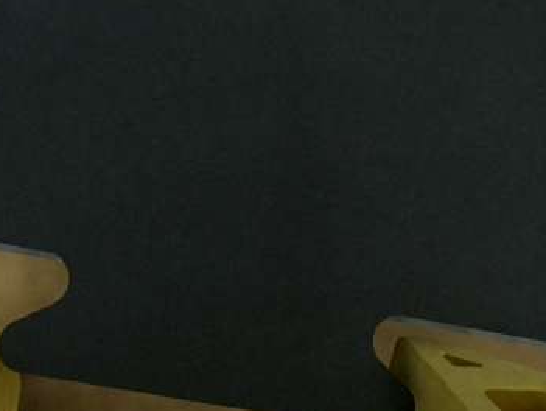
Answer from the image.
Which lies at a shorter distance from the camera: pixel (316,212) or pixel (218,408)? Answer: pixel (316,212)
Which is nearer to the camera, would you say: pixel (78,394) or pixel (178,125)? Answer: pixel (178,125)
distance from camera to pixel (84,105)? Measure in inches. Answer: approximately 3.5 inches
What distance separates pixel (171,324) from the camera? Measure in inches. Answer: approximately 3.3 inches
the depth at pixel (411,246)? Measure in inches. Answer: approximately 3.6 inches
